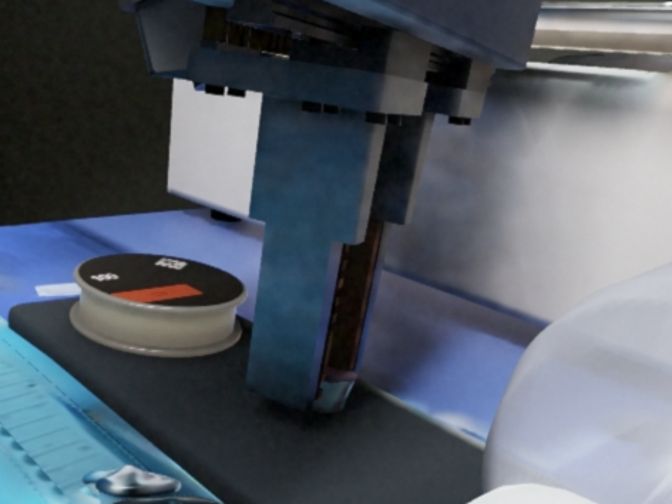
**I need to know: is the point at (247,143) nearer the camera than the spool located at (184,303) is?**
No.

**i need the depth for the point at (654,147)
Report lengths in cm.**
21.2 centimetres.

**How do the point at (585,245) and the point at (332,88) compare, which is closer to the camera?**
The point at (332,88).

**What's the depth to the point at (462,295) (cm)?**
26.1 centimetres.

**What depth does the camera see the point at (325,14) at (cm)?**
9.9 centimetres.

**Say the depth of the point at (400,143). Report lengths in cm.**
16.5 centimetres.

